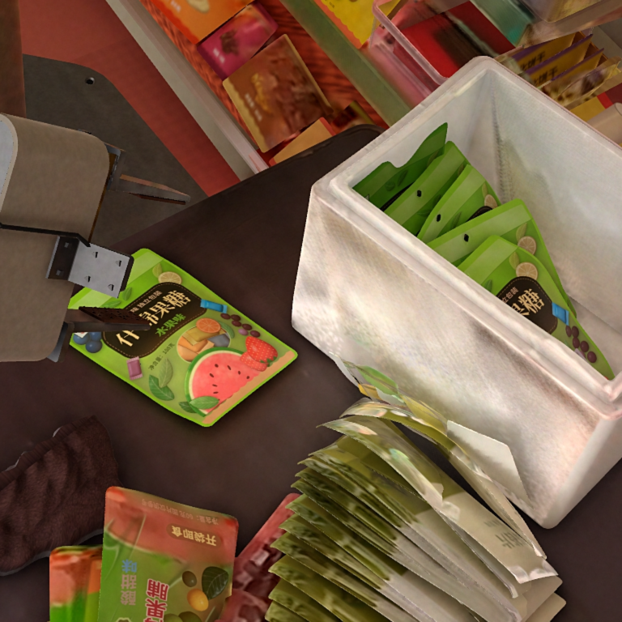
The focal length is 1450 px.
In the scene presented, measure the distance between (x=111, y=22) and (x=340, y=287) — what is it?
4.707 feet

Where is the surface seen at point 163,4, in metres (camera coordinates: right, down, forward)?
(-0.220, -0.456, 2.161)

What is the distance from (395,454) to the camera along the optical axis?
105.7 centimetres

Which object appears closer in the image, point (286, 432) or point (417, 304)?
point (417, 304)

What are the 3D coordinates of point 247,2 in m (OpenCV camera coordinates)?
(-0.093, -0.452, 2.126)

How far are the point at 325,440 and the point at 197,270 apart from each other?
192 mm

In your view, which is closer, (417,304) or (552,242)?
(417,304)

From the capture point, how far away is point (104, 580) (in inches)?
38.24

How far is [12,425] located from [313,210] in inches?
11.18

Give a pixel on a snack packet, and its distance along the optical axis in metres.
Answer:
[492,460], 1.059 metres

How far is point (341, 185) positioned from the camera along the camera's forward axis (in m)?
1.050

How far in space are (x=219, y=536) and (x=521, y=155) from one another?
1.293 feet

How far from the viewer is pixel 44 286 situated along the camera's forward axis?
0.896 m

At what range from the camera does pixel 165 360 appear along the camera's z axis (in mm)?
1140

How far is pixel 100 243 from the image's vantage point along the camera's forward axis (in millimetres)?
1672

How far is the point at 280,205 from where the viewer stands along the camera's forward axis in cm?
127.1

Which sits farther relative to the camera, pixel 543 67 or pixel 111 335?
pixel 543 67

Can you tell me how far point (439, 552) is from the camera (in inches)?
39.87
